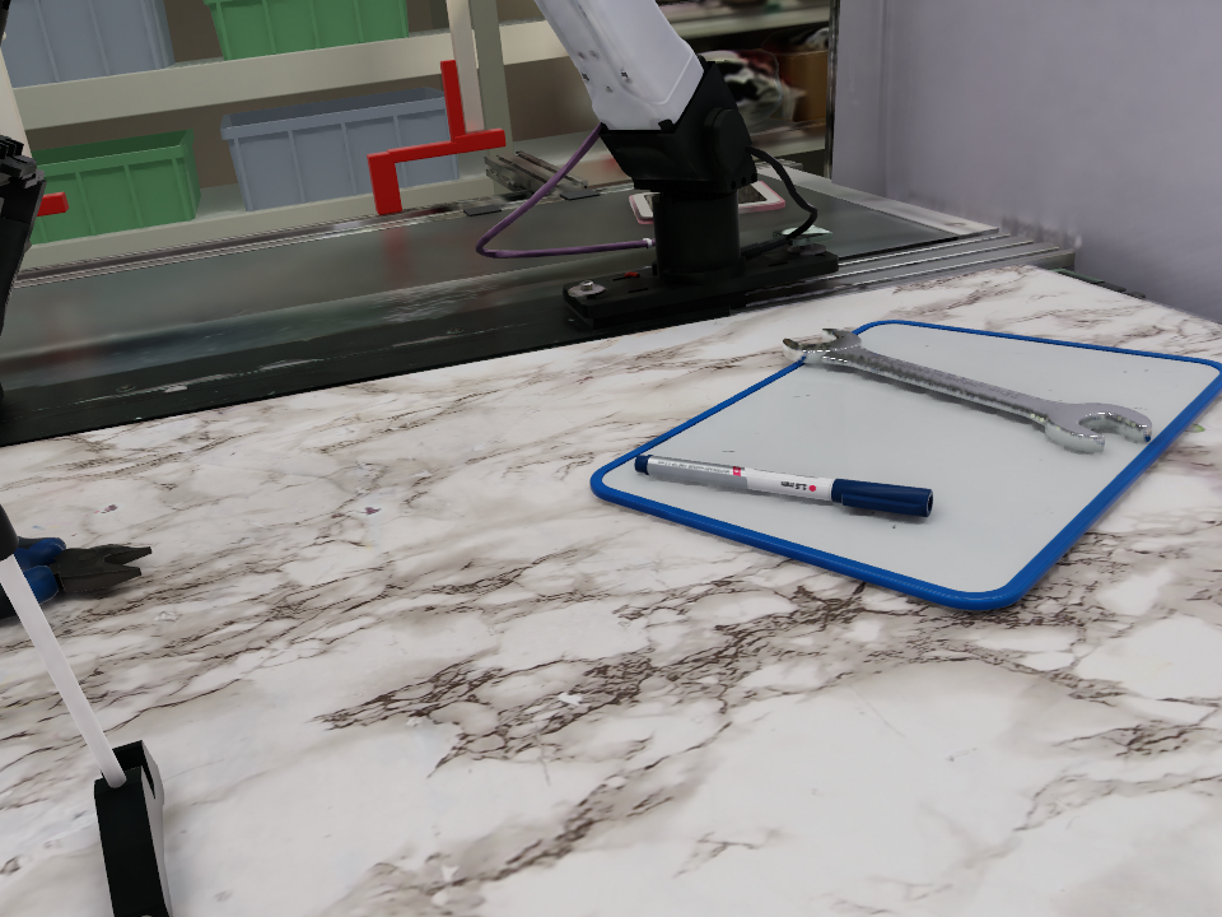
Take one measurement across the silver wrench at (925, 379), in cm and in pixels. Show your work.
True size ≈ 21.6 cm
Opposite edges: (783, 341), (1149, 441)
Size in the image = √((1149 - 783)² + (441 - 341)²) = 379 px
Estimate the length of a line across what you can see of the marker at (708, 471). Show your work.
True size ≈ 9.8 cm
Opposite edges: (635, 461), (830, 489)
Size in the image = √((830 - 635)² + (489 - 461)²) = 197 px
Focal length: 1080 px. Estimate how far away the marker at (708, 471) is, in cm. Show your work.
Depth = focal length · true size / size in the image = 1080 · 9.8 / 197 = 53.7 cm
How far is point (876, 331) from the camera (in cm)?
69.7
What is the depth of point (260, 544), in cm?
52.4
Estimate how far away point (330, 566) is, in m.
0.495
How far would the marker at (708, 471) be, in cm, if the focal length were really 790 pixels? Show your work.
Depth = focal length · true size / size in the image = 790 · 9.8 / 197 = 39.3 cm
